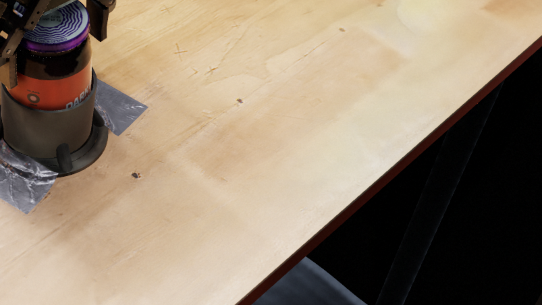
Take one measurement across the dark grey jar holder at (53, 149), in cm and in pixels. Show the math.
True span ≈ 9.4 cm
Edges: (1, 102), (90, 165)
Span in pixels = √((90 − 1)² + (165 − 102)²) = 109 px
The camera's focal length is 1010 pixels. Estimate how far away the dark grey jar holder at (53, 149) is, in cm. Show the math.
Distance from the camera = focal length × true span ÷ span in pixels = 1010 × 9.4 ÷ 109 = 87.1 cm
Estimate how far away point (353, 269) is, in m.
1.826
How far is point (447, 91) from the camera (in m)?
1.002
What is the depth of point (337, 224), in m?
0.892
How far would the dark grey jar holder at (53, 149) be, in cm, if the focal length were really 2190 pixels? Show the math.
Distance from the camera = focal length × true span ÷ span in pixels = 2190 × 9.4 ÷ 109 = 188.9 cm
